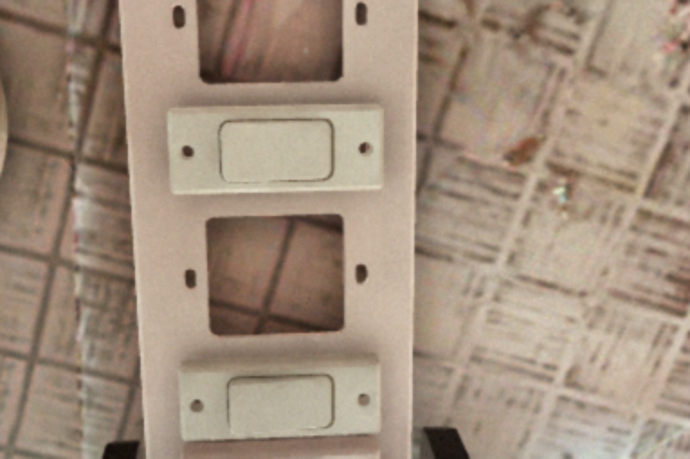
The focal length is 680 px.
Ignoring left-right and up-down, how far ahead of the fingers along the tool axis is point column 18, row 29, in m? Measured along the approach axis, the fingertips are short of point column 18, row 29 by 0.059 m.
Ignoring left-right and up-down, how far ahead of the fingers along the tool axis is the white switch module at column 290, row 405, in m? Measured along the approach axis, the fingertips are short of the white switch module at column 290, row 405 by 0.017 m.
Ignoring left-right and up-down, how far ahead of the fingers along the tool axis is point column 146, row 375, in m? Measured along the approach axis, the fingertips are short of point column 146, row 375 by 0.026 m.
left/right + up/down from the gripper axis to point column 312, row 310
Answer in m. The sideways and vertical offset from the gripper's axis to point column 312, row 310 is 0.012 m to the right and 0.014 m up.
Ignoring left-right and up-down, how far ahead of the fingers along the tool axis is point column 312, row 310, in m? Measured along the approach axis, the fingertips are short of point column 312, row 310 by 0.049 m.
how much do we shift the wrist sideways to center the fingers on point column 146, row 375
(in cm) Lining my fingers up with point column 146, row 375 takes a sideways move of 3.7 cm to the left.
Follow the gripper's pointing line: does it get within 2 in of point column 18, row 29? no
